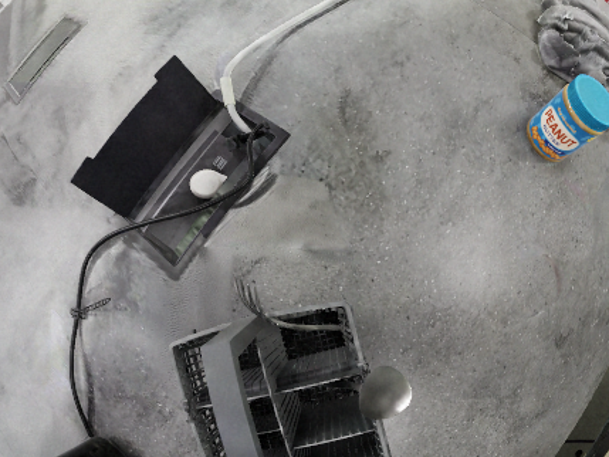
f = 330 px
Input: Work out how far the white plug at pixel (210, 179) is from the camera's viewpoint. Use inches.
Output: 15.8 inches
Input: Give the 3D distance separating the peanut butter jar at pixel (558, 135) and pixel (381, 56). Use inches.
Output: 10.4 inches
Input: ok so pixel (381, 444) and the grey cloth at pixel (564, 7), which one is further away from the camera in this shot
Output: the grey cloth at pixel (564, 7)
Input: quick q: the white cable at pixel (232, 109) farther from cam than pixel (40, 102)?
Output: no
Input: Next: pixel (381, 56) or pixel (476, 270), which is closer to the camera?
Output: pixel (476, 270)
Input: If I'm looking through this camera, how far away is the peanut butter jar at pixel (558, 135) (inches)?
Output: 12.6 inches
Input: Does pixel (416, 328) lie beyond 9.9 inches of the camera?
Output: yes
